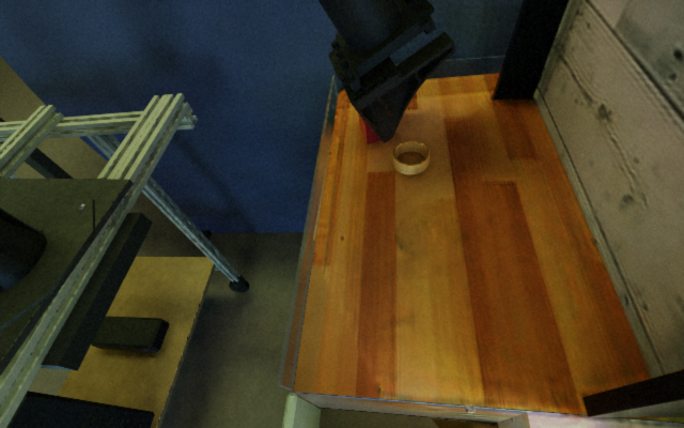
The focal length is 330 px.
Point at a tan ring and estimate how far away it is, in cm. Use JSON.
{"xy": [408, 147], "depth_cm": 37.1}
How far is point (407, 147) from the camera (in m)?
0.371
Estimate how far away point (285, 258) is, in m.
0.951
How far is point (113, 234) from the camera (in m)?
0.308
